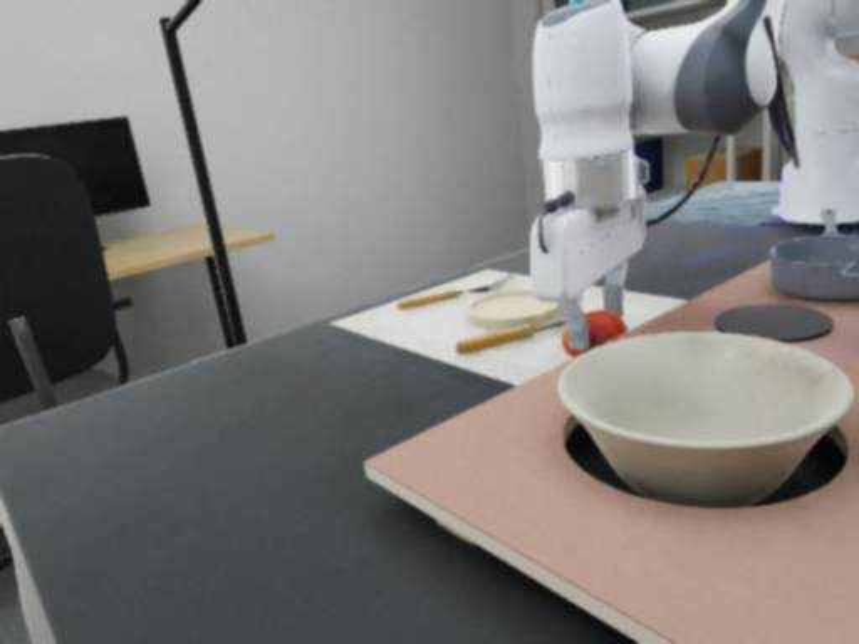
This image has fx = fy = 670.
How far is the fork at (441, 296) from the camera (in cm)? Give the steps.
Actual span ≈ 17.9 cm
Edge pixels: (397, 307), (511, 279)
Apparent span = √((511 - 397)² + (307 - 279)²) = 117 px
Distance = focal length · actual span / apparent span = 670 · 17.9 / 117 = 102.5 cm
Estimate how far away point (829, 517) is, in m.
0.361
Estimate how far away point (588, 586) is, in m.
0.336
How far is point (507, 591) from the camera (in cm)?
39.9
